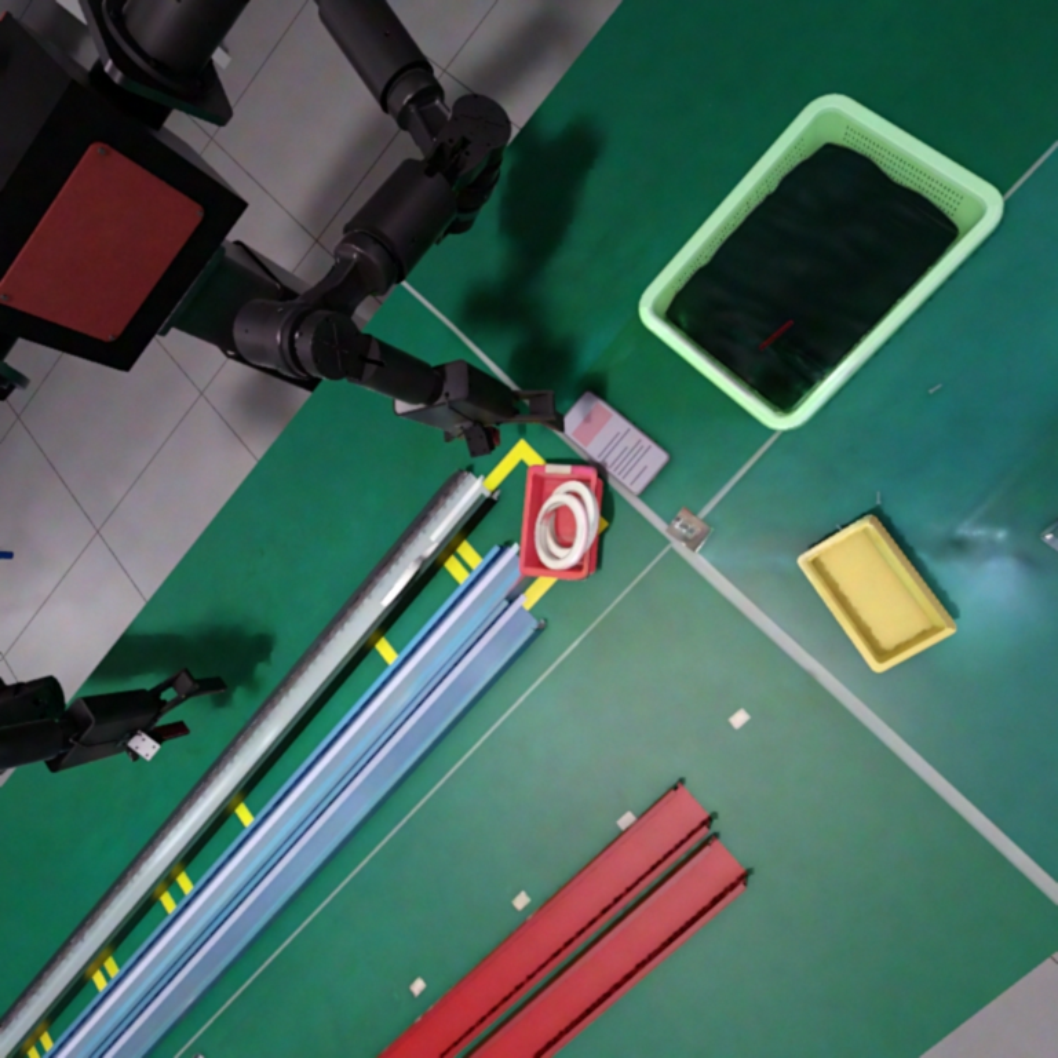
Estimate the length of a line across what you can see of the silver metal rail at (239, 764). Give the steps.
Actual size ≈ 7.8 cm
Edge pixels: (222, 750), (260, 782)
Size in the image = √((260 − 222)² + (782 − 750)²) = 50 px
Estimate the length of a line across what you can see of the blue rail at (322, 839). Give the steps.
Actual size ≈ 6.9 cm
Edge pixels: (303, 822), (337, 854)
Size in the image = √((337 − 303)² + (854 − 822)²) = 47 px
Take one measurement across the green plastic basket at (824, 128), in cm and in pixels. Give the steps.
Actual size ≈ 25.8 cm
Edge pixels: (737, 184), (899, 326)
Size in the image = √((899 − 737)² + (326 − 184)²) = 215 px
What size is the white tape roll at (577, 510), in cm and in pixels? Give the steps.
Actual size ≈ 9.9 cm
Edge pixels: (557, 568), (567, 494)
Size in the image = √((567 − 557)² + (568 − 494)²) = 75 px
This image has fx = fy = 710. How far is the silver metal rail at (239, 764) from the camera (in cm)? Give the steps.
Depth = focal length × actual size / size in the image = 710 × 7.8 / 50 = 110.8 cm
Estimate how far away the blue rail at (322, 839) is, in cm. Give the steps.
Depth = focal length × actual size / size in the image = 710 × 6.9 / 47 = 104.2 cm
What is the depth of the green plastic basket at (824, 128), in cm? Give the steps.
Depth = focal length × actual size / size in the image = 710 × 25.8 / 215 = 85.2 cm
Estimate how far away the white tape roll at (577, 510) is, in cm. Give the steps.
Depth = focal length × actual size / size in the image = 710 × 9.9 / 75 = 93.7 cm
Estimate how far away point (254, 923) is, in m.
1.11
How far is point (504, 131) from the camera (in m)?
0.74
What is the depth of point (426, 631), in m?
1.00
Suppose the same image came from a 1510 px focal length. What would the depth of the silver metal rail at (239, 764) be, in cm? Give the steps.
Depth = focal length × actual size / size in the image = 1510 × 7.8 / 50 = 235.6 cm
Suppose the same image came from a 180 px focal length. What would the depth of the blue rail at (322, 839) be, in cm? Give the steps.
Depth = focal length × actual size / size in the image = 180 × 6.9 / 47 = 26.4 cm
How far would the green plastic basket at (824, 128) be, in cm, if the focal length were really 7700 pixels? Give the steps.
Depth = focal length × actual size / size in the image = 7700 × 25.8 / 215 = 924.0 cm
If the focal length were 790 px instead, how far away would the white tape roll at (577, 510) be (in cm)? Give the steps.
Depth = focal length × actual size / size in the image = 790 × 9.9 / 75 = 104.3 cm
